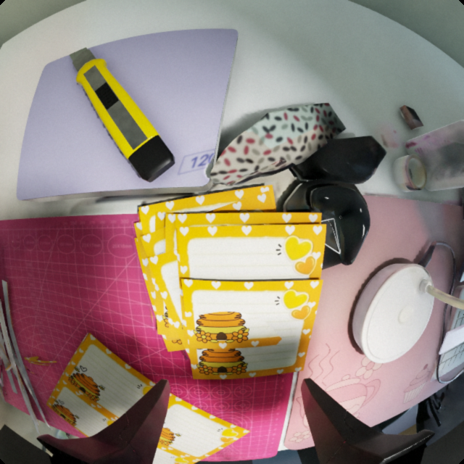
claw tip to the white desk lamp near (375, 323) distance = 122 millimetres.
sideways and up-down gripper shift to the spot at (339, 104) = 96 millimetres right; 189 millimetres up.
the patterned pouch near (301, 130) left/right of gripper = Right.
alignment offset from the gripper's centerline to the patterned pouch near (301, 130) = 45 millimetres right; 148 millimetres up.
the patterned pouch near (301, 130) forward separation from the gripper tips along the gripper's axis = 61 millimetres.
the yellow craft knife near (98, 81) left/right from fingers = 94 millimetres left.
